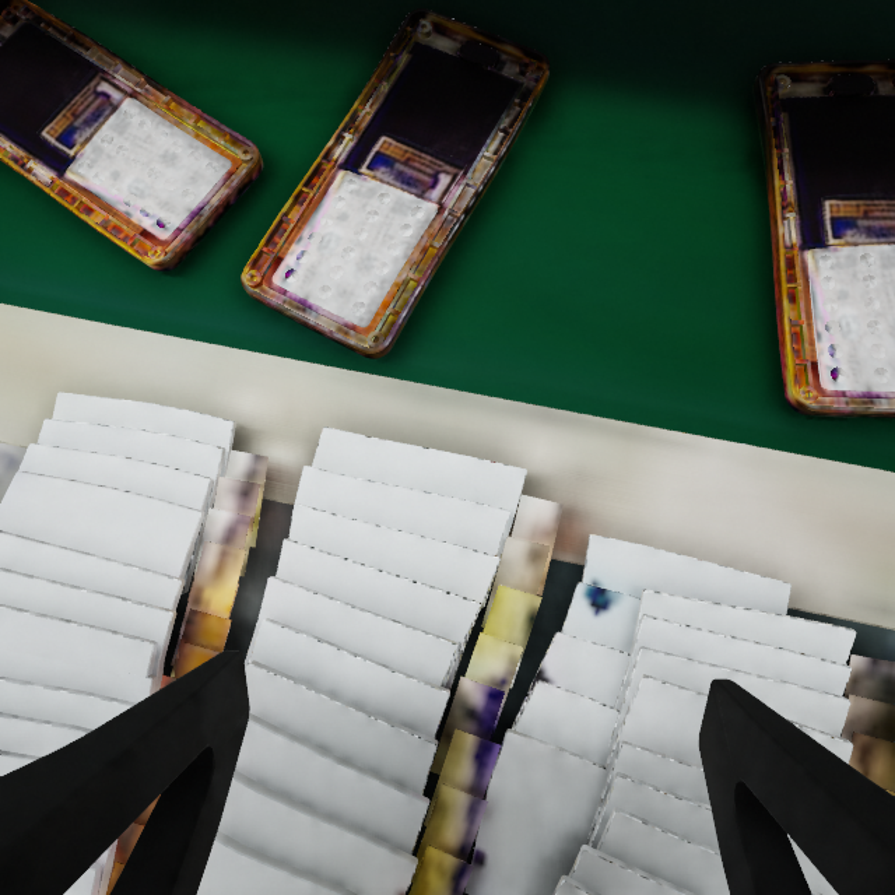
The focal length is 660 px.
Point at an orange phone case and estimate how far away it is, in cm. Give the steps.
Location: (111, 122)
Edge pixels: (56, 201), (140, 71)
Size in pixels = sqrt((140 - 56)^2 + (201 - 71)^2) = 155 px
Physical size: about 5.6 cm
Distance = focal length * physical size / size in pixels = 660 * 5.6 / 155 = 23.8 cm
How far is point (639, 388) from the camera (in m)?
0.208
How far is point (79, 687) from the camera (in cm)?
17.3
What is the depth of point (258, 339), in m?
0.217
